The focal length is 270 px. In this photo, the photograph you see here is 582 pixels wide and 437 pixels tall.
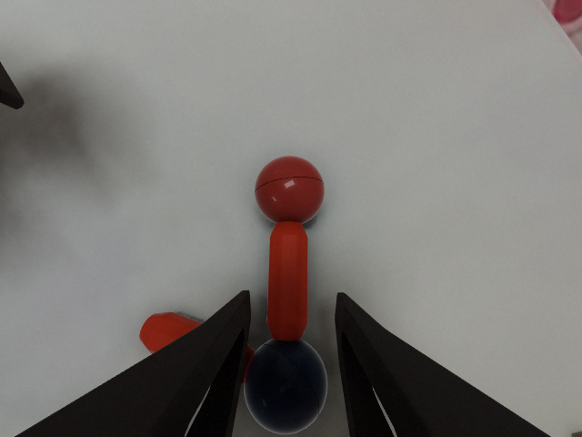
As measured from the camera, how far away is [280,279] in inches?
4.57

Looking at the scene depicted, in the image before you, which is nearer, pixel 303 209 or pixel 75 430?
pixel 75 430

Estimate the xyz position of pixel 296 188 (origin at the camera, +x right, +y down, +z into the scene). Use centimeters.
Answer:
(0.3, -1.3, 11.8)

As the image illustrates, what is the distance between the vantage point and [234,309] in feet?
0.285

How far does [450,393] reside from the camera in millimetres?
48

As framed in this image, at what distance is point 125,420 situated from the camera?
1.62 inches

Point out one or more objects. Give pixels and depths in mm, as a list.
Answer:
- red ball (275, 188): 119 mm
- red stick (288, 252): 119 mm
- dark blue ball (296, 393): 98 mm

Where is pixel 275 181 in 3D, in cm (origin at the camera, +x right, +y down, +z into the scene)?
(-0.7, -1.6, 11.9)

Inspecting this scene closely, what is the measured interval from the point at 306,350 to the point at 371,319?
42 mm

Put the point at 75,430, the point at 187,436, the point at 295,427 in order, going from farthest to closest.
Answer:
the point at 295,427 → the point at 187,436 → the point at 75,430

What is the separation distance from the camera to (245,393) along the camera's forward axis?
10.5 centimetres

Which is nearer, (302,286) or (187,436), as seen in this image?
(187,436)

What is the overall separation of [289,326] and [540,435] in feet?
0.269

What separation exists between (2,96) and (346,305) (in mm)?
121

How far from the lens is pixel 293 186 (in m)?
0.118

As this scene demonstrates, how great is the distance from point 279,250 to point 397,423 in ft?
0.253

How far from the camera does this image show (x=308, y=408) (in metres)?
0.099

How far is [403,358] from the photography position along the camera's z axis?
6.0 centimetres
